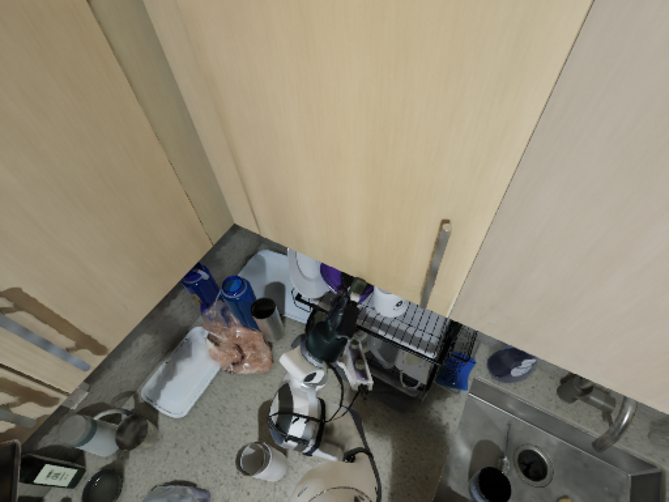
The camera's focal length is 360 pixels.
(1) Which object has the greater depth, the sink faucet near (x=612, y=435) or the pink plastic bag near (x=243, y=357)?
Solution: I'd go with the pink plastic bag.
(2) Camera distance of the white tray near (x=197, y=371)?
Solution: 117.4 centimeters from the camera.
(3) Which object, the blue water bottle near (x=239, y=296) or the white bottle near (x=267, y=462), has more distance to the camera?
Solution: The blue water bottle sits farther back.
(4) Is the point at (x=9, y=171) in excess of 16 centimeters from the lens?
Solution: yes
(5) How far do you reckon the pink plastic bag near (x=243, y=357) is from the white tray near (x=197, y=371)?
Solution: About 16.3 centimeters apart.
